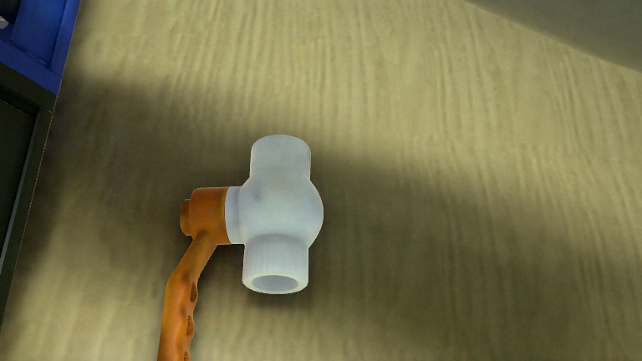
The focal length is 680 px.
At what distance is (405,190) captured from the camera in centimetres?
35.9

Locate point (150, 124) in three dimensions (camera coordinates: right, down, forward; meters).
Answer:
(-0.091, -0.030, 0.365)

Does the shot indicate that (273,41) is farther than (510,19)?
Yes

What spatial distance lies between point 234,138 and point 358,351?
130 mm

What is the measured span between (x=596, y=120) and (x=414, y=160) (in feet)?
0.369

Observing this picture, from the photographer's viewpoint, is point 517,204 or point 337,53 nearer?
point 517,204

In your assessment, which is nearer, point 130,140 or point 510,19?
point 510,19

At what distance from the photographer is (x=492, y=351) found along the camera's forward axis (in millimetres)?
321

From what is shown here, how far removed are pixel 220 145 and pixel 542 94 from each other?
0.188m

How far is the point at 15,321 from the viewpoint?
0.309m

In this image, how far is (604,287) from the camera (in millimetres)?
342

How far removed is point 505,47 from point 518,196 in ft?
0.337

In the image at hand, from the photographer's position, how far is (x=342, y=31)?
0.408 meters

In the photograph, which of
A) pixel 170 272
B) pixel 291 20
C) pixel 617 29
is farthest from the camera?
pixel 291 20

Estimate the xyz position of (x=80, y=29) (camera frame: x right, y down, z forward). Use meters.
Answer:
(-0.138, -0.086, 0.392)

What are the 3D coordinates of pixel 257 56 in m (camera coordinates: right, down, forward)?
(-0.036, -0.071, 0.394)

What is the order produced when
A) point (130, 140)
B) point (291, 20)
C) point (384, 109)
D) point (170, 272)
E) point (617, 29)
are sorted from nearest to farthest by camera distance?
point (617, 29)
point (170, 272)
point (130, 140)
point (384, 109)
point (291, 20)

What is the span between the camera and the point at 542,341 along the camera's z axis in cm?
32.5

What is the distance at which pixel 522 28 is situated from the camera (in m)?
0.422

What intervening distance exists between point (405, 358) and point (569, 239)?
11.0cm

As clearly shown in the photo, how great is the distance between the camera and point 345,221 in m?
0.347

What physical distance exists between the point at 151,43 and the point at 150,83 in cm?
2.9

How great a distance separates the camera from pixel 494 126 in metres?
0.384
